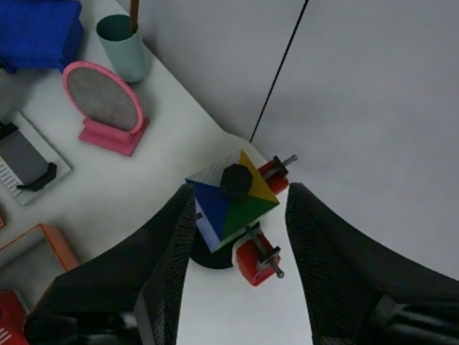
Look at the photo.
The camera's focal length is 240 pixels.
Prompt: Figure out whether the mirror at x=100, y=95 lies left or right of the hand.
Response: left

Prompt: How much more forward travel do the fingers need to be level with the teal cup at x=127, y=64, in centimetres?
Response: 36.7 centimetres

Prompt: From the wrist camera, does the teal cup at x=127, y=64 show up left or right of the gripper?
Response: left

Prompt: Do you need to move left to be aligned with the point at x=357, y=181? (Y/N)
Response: N

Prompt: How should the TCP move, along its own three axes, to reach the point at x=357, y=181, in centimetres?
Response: right: 15.0 centimetres, then down: 8.9 centimetres, then forward: 15.9 centimetres

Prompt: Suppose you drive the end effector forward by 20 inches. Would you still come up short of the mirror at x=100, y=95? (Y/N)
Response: N

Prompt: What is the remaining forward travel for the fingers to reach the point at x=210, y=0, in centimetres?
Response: 28.3 centimetres

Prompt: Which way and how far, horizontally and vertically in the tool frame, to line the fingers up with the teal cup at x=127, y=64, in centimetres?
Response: left: 20.1 centimetres, then up: 2.7 centimetres

